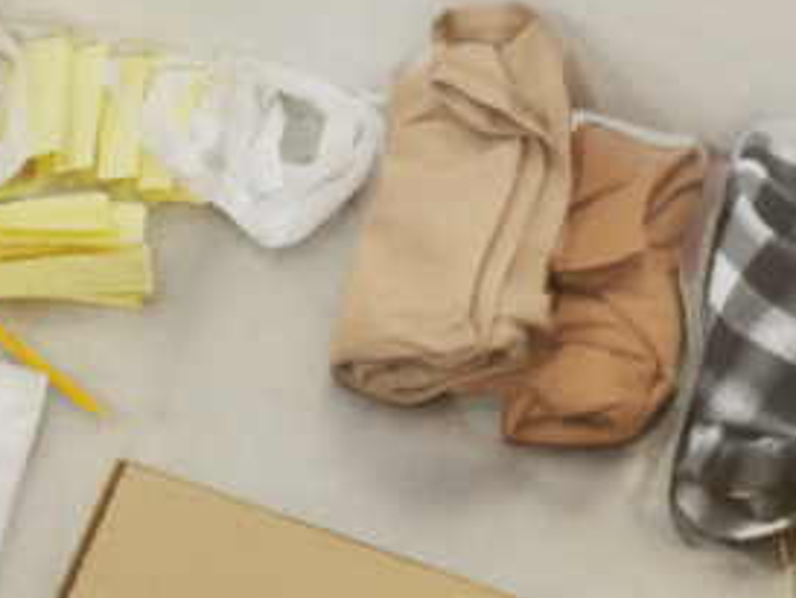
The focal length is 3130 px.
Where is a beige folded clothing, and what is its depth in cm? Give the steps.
Pixel: (450, 299)
Opposite edges: (424, 408), (526, 0)
Size in pixels = √((526 - 424)² + (408 - 0)²) = 421 px
Physical size ≈ 26.1 cm
Depth = focal length · physical size / size in pixels = 3130 · 26.1 / 421 = 194.0 cm
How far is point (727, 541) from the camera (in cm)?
188.4
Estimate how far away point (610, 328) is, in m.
1.913
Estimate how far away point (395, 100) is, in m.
2.000
